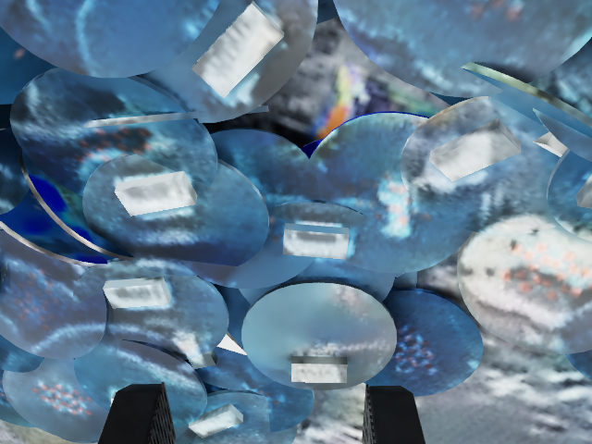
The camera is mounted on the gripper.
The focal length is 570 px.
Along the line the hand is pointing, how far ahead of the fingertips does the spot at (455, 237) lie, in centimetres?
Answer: Around 1.5 centimetres
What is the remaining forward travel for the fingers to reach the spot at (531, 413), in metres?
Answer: Around 0.015 metres
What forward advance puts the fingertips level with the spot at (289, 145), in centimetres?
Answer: Around 2.1 centimetres
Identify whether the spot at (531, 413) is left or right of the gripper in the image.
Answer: Right
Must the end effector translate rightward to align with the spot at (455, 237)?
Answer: Yep
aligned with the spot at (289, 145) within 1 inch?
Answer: Nope
